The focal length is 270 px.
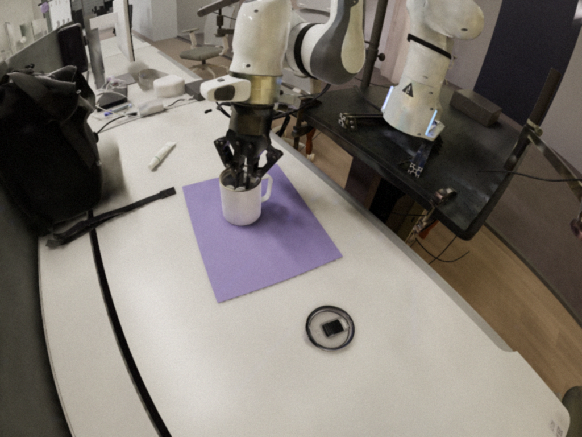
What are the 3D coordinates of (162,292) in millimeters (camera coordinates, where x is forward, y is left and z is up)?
(451, 234, -135)

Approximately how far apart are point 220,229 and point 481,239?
1841 mm

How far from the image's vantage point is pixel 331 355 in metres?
0.406

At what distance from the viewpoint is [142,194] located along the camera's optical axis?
61.5 centimetres

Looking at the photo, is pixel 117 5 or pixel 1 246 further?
pixel 117 5

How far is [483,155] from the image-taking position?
2.464ft

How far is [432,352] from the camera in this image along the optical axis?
0.412 metres

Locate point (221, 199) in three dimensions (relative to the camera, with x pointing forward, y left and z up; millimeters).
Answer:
(544, 140, 39)

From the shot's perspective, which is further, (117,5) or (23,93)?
(117,5)

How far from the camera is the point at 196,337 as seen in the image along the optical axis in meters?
0.404

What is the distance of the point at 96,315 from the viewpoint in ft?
1.294

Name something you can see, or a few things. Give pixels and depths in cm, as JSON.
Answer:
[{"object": "monitor", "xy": [92, 25], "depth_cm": 87.0}, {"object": "purple mat", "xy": [258, 250], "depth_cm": 53.6}, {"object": "dark rectangular box", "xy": [478, 112], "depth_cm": 95.1}, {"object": "black backpack", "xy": [31, 145], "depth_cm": 37.0}]

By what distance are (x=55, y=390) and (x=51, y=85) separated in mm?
571

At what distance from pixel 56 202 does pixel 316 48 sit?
62.9 centimetres

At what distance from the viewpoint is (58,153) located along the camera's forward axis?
432 mm

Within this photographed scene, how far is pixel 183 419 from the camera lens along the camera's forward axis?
12.17 inches

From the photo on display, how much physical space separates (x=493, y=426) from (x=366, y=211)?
0.561 metres

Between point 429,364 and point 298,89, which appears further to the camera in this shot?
point 298,89
